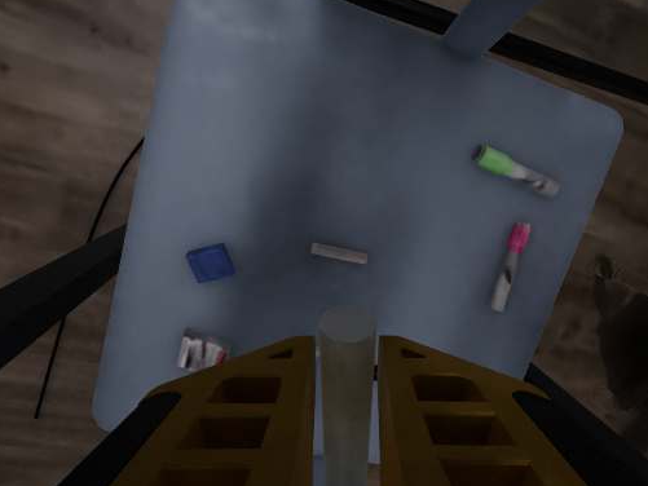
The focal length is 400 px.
Q: Does the blue eraser block @ (x=217, y=264) lie beyond 0.23m of the camera? Reply YES or NO.
A: YES
Q: Distance, the blue eraser block @ (x=217, y=264) to point (x=127, y=266) in m? Roughly is fine.
A: ~0.09m
Q: Which one is less deep in the scene, point (x=401, y=339) or the green capped marker @ (x=550, y=186)?
A: point (x=401, y=339)
Q: How far is point (x=541, y=195) from where the picture was taken in m? Roughly is fine.
A: ~0.41m
